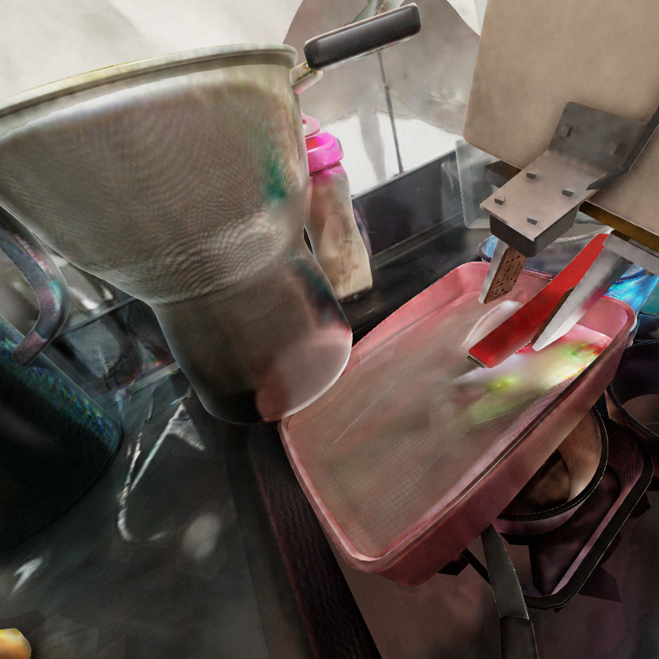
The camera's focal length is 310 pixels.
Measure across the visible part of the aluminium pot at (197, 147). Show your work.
True size ≈ 19.3 cm
Edges: (165, 53), (241, 424)
Size in pixels = sqrt((241 - 165)^2 + (424 - 53)^2) = 379 px
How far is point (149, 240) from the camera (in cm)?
13.3
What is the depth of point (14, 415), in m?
0.186
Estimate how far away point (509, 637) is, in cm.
15.2
